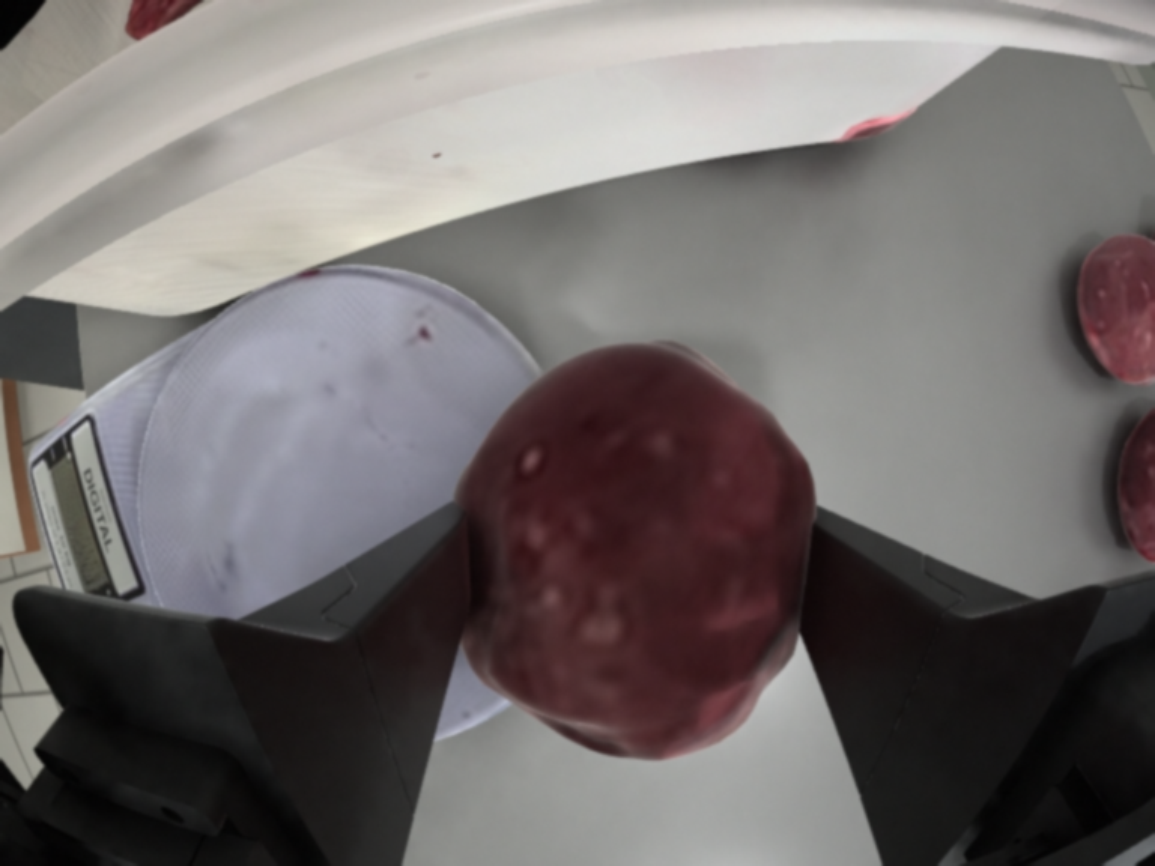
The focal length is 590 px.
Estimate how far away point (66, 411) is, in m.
1.031
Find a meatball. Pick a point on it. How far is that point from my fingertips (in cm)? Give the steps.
Where the fingertips would meet: at (625, 526), depth ≈ 11.1 cm
Meatball: at (656, 532), depth ≈ 8.2 cm
Ahead = object depth - fingertip depth = 8.2 - 11.1 = -2.9 cm
Right of the fingertips ≈ 0.2 cm
Down from the fingertips ≈ -0.4 cm
Straight-line distance = √(ahead² + right² + down²) = √((-2.9)² + 0.2² + (-0.4)²) = 2.9 cm
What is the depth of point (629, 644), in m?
0.079
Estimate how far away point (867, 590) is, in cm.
7.5
